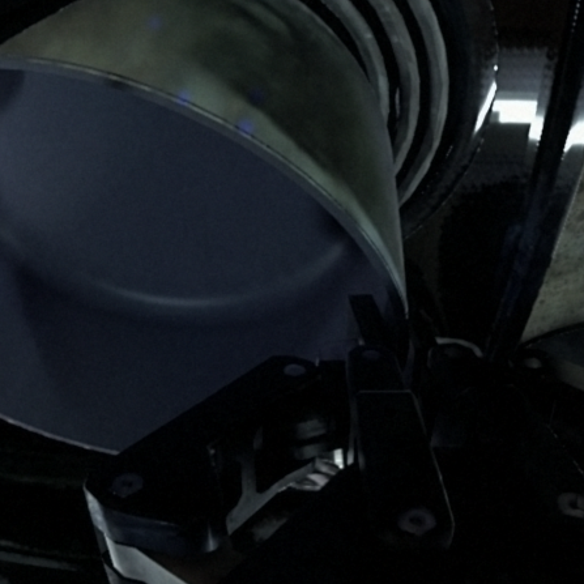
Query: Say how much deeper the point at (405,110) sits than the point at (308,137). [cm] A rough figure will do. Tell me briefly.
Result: Something like 9 centimeters.
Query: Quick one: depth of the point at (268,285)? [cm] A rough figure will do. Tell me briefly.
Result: 25 centimeters, roughly.
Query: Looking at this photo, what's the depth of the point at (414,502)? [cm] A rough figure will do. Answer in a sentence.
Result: It's about 7 centimeters away.
